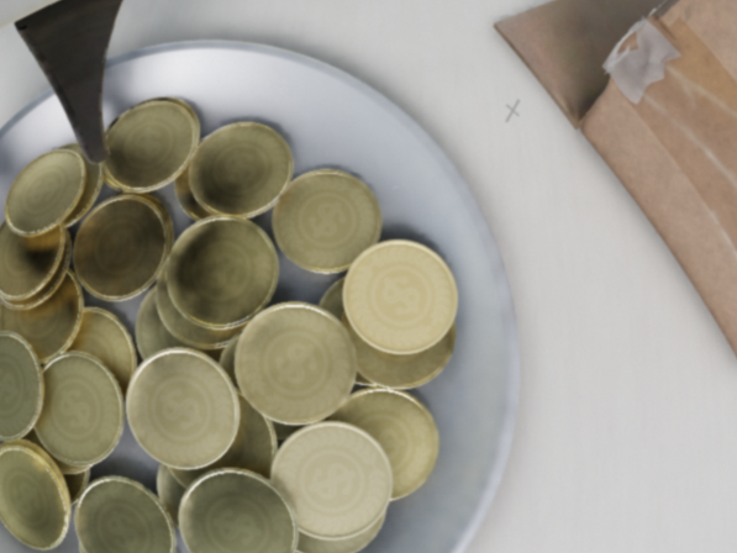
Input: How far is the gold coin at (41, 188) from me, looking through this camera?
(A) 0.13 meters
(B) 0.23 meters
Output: (A) 0.13 meters
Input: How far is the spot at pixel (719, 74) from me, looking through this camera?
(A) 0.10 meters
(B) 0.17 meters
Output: (A) 0.10 meters
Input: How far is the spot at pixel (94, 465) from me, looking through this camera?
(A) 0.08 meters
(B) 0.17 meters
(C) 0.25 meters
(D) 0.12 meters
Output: (D) 0.12 meters
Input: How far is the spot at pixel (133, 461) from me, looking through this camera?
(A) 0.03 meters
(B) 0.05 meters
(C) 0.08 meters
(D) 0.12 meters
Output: (D) 0.12 meters
